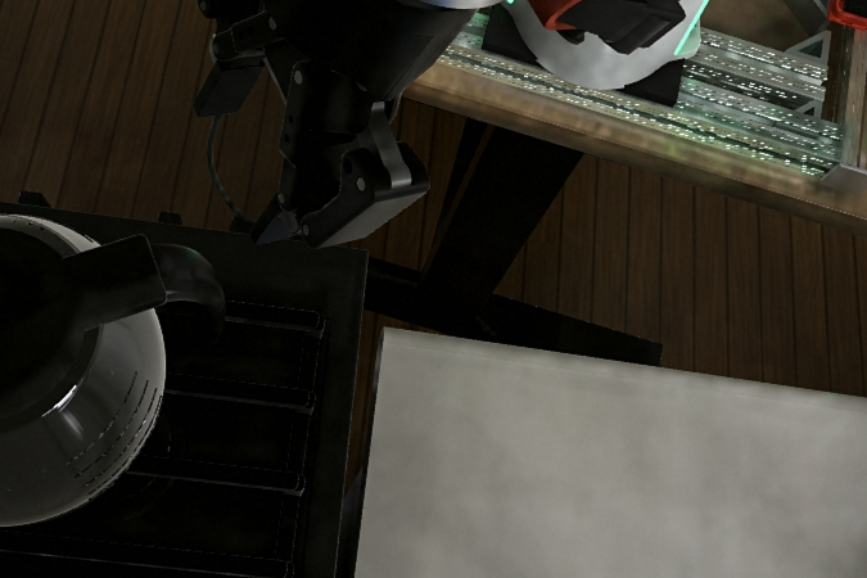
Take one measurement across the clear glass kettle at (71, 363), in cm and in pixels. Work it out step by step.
True span ≈ 14.5 cm
Endpoints: (71, 227), (71, 510)
Apparent span = 510 - 227 = 283 px
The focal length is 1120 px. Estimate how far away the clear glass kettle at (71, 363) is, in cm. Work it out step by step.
Distance = focal length * true span / apparent span = 1120 * 14.5 / 283 = 57.4 cm
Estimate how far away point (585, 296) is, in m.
1.760
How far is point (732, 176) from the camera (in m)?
0.975
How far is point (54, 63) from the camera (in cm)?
178.6
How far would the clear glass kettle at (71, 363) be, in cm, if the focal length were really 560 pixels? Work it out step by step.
Distance = focal length * true span / apparent span = 560 * 14.5 / 283 = 28.7 cm
